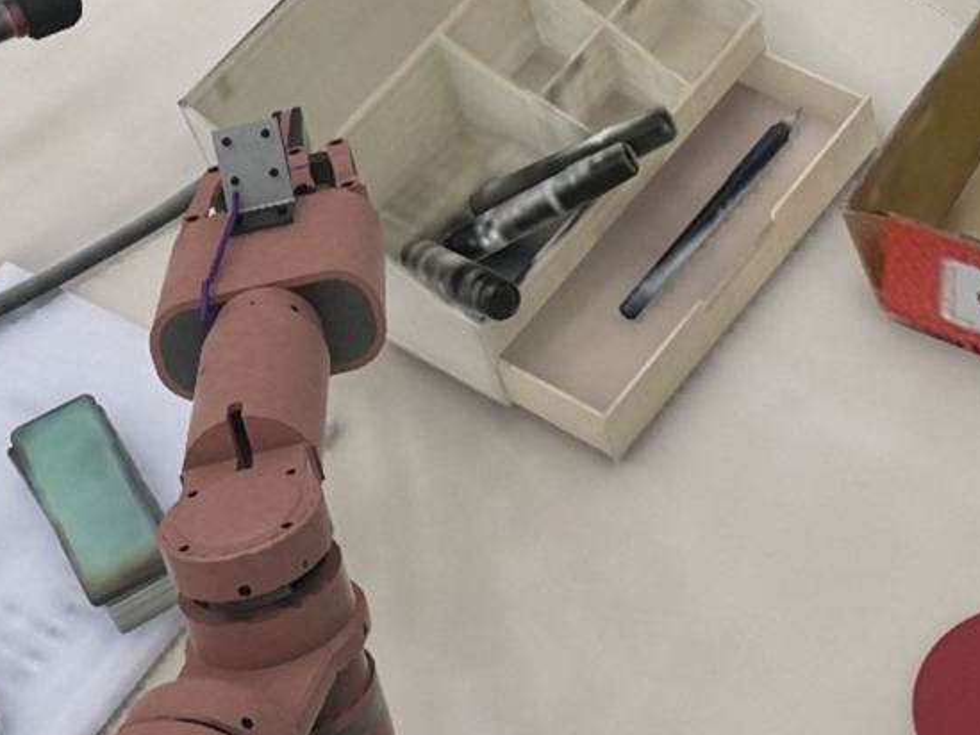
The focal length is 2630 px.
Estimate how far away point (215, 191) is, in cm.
110.3
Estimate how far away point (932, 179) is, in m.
1.20
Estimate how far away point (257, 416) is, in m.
0.89
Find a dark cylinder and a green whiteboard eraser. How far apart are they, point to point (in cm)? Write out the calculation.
Dark cylinder: pixel (477, 236), depth: about 118.7 cm
Green whiteboard eraser: pixel (68, 446), depth: about 117.7 cm
Gap in the image plane: about 20.5 cm
Depth gap = 118.7 - 117.7 = 1.0 cm
Total distance = sqrt(gap in the image plane^2 + depth gap^2) = sqrt(20.5^2 + 1.0^2) = 20.5 cm
